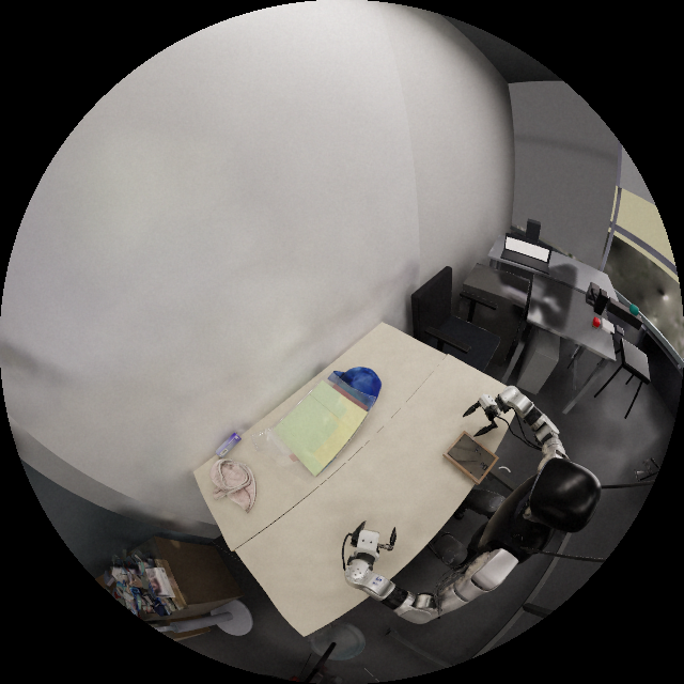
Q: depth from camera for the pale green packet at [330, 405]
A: Approx. 0.88 m
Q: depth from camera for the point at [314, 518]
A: Approx. 0.62 m
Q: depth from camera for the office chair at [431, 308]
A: Approx. 1.40 m
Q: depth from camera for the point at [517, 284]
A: Approx. 1.46 m
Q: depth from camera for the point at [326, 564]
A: Approx. 0.50 m
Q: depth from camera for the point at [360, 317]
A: Approx. 1.14 m
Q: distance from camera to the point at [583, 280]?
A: Approx. 1.25 m
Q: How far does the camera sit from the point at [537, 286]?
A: Approx. 1.29 m
